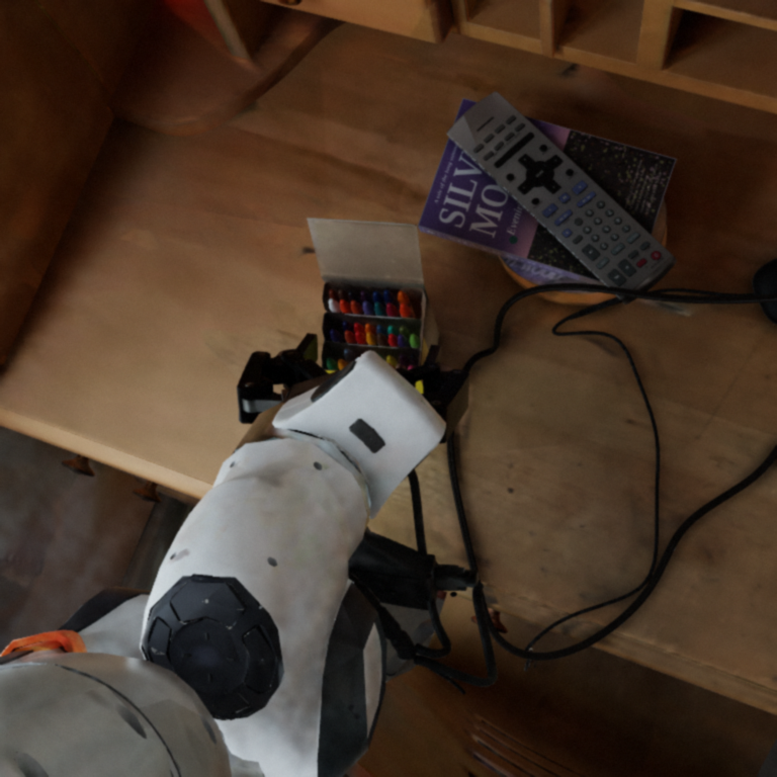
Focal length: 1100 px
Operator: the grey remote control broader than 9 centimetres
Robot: no
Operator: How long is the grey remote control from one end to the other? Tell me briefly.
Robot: Around 19.0 centimetres long.
